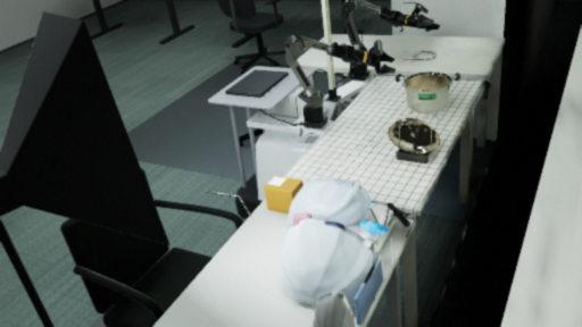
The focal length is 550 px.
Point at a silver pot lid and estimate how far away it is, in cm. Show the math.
Pixel: (415, 125)
Edges: (388, 135), (438, 135)
Size in pixels = 438 - 388 = 50 px
Real size ≈ 20.5 cm
Depth = focal length · real size / size in pixels = 550 · 20.5 / 50 = 225.5 cm
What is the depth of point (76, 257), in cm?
206.9
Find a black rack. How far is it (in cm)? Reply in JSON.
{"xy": [415, 158], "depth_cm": 227.9}
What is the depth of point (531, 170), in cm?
343.4
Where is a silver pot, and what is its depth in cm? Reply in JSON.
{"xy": [434, 94], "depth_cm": 260.0}
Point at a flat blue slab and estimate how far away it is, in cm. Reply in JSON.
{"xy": [362, 295], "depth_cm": 155.0}
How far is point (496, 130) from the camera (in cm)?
372.7
